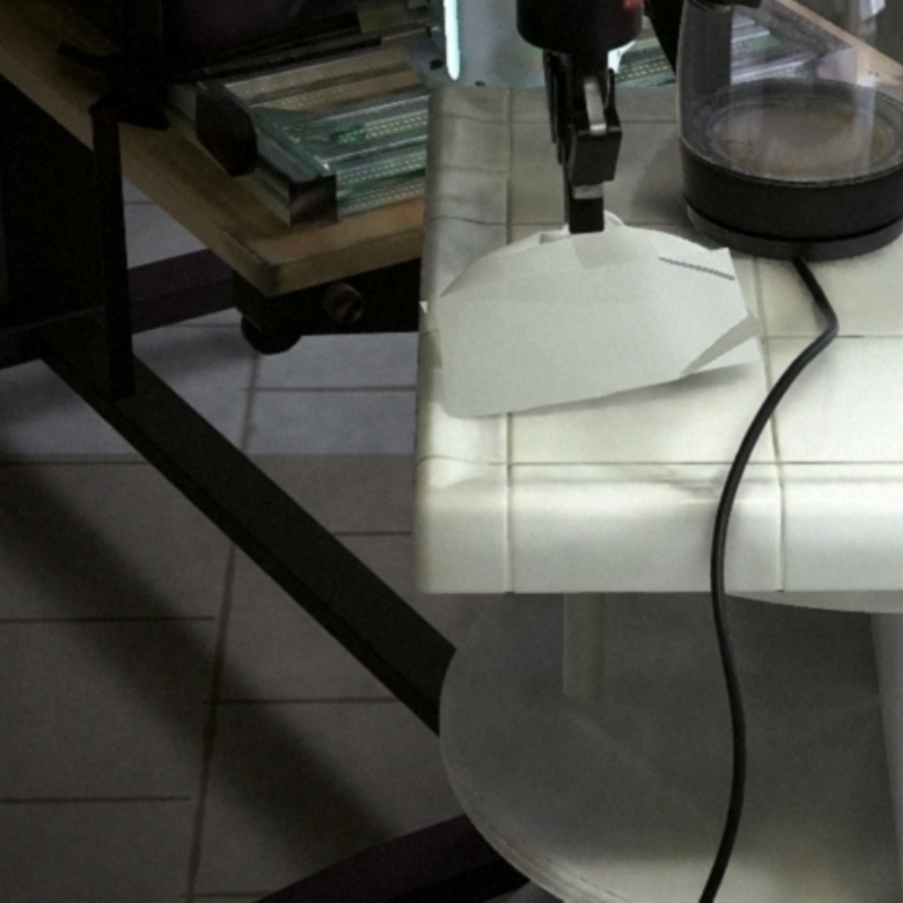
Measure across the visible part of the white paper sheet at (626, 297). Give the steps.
Real size ≈ 17.9 cm
Opposite edges: (440, 339), (735, 274)
Size in the image = √((735 - 440)² + (339 - 274)²) = 302 px
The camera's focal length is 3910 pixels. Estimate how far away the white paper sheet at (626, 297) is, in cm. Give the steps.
Depth = focal length × real size / size in the image = 3910 × 17.9 / 302 = 231.8 cm
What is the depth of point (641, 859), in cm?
244.6
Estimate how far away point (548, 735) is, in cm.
256.3
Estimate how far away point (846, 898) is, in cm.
241.7
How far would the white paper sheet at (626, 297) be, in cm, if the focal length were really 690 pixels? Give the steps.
Depth = focal length × real size / size in the image = 690 × 17.9 / 302 = 40.9 cm
